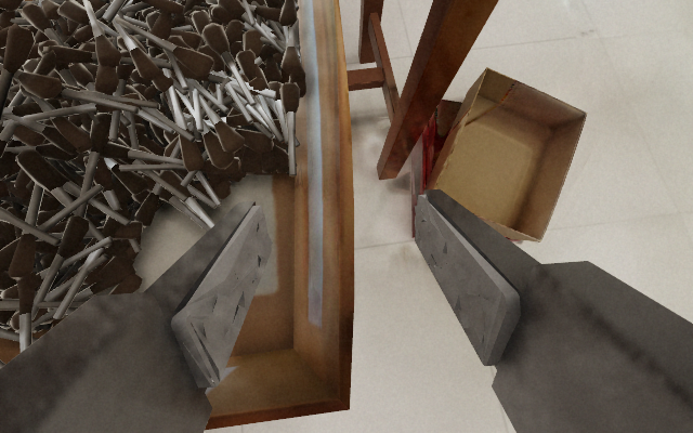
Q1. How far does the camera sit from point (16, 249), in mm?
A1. about 88 millimetres

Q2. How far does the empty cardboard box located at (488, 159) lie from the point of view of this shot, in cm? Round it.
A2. about 60 centimetres

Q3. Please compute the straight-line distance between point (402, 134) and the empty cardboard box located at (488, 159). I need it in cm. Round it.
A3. about 26 centimetres

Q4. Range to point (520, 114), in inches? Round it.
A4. about 25 inches

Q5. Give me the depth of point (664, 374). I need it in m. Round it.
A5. about 0.02 metres

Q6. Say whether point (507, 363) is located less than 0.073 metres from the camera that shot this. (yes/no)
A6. yes

